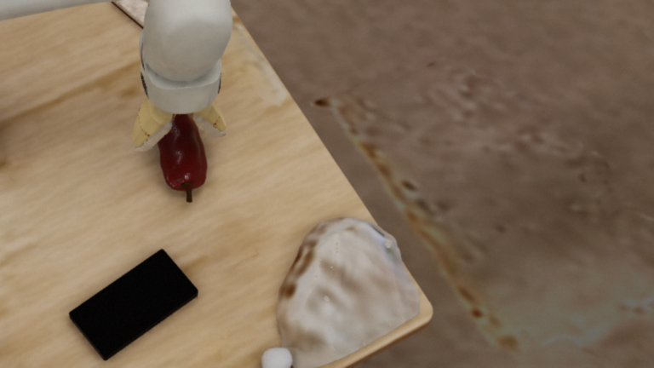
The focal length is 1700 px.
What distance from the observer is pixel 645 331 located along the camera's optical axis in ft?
7.719

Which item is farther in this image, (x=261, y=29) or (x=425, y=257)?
(x=261, y=29)

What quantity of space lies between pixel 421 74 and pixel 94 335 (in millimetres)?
880

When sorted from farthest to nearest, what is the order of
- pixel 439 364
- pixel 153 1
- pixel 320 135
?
1. pixel 320 135
2. pixel 439 364
3. pixel 153 1

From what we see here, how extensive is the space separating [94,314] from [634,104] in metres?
1.038

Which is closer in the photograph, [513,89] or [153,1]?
[153,1]

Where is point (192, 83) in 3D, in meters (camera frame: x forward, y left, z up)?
(1.722, 0.136, 0.101)

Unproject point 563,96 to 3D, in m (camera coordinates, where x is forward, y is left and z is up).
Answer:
(2.522, -0.351, 0.130)

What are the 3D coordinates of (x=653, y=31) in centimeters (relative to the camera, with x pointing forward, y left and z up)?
(259.1, -49.8, 23.3)

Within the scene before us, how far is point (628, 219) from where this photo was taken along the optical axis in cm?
243.4

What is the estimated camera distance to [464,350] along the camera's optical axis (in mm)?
2317

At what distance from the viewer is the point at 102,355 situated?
70.51 inches

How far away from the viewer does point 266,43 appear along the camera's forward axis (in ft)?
8.279

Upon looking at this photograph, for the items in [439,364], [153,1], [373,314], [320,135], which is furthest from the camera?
[320,135]

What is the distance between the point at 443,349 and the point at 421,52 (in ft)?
1.569

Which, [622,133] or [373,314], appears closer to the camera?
[373,314]

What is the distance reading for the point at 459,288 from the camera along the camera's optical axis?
92.94 inches

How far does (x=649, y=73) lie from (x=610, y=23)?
0.102 m

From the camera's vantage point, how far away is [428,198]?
7.952ft

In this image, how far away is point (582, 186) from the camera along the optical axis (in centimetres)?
245.3

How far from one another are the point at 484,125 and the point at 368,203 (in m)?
0.220

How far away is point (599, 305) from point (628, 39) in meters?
0.450

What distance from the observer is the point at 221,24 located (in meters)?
1.606
